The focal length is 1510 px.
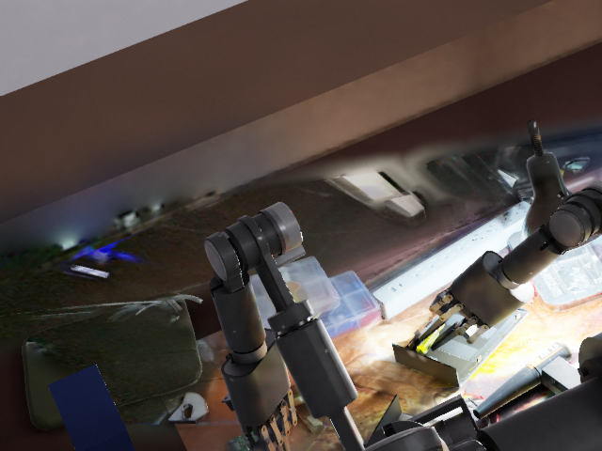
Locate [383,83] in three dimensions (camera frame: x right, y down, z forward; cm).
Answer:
(14.9, -25.8, 273.2)

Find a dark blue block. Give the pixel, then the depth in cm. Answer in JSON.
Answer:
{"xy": [89, 419], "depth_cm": 202.8}

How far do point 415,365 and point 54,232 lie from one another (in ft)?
2.458

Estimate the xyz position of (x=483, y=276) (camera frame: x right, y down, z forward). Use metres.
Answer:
(0.252, 0.071, 2.093)

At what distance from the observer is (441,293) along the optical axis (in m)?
2.197

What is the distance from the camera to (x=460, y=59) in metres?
2.768

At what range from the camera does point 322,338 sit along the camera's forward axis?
5.630 ft

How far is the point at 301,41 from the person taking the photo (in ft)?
9.369

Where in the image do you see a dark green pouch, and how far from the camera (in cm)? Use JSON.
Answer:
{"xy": [156, 330], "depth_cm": 241.0}

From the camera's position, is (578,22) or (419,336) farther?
(578,22)

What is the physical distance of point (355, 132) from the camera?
2765 mm

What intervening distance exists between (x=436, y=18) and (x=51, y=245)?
32.58 inches

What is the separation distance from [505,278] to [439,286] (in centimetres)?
30.5

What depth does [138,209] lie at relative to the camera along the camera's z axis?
2679 millimetres

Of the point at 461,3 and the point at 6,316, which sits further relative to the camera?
the point at 461,3

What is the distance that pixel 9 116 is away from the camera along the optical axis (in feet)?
9.416

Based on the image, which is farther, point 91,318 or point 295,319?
point 91,318

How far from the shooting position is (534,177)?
7.016ft

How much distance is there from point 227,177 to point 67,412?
2.526 feet
